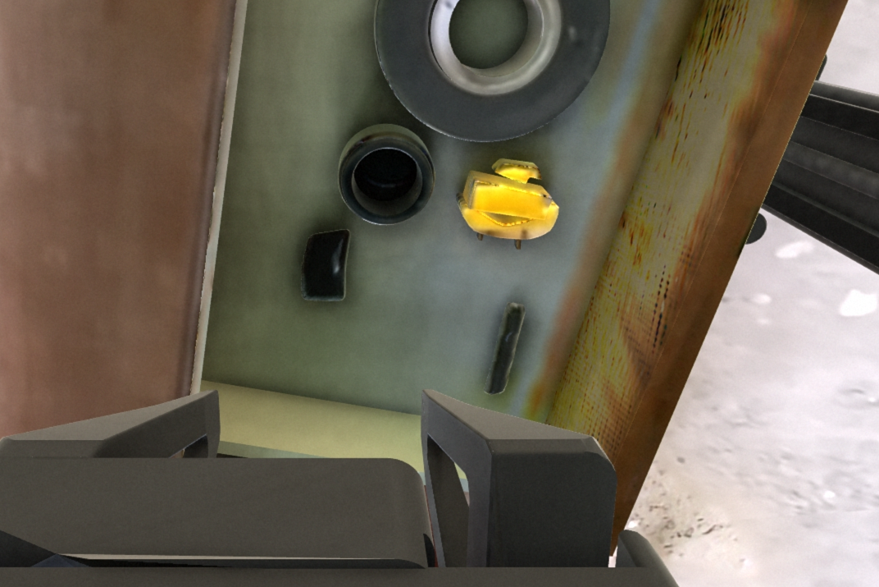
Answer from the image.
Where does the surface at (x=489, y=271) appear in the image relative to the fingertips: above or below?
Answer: In the image, the surface at (x=489, y=271) is above the fingertips.
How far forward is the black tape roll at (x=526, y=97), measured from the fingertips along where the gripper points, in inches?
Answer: The black tape roll at (x=526, y=97) is 2.4 inches ahead.
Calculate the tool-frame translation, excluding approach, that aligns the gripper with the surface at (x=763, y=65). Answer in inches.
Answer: To line the gripper up with the surface at (x=763, y=65) in its own frame, it should move 5.0 inches right and 3.7 inches up.
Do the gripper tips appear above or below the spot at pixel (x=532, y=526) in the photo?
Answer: In the photo, the gripper tips are above the spot at pixel (x=532, y=526).
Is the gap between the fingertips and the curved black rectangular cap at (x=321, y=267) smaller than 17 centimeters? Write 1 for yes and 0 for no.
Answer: 1
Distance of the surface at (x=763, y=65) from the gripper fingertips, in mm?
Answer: Around 161 millimeters to the surface at (x=763, y=65).
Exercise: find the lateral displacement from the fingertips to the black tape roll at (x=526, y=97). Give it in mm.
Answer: Roughly 68 millimeters right for the black tape roll at (x=526, y=97).
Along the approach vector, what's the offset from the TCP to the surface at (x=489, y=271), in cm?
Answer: Roughly 8.9 centimeters ahead of the tips.
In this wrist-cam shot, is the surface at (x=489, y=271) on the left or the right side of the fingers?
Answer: From what I can see, right.
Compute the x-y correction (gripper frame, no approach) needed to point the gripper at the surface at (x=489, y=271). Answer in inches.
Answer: To line the gripper up with the surface at (x=489, y=271) in its own frame, it should move 2.5 inches right and 0.5 inches up.
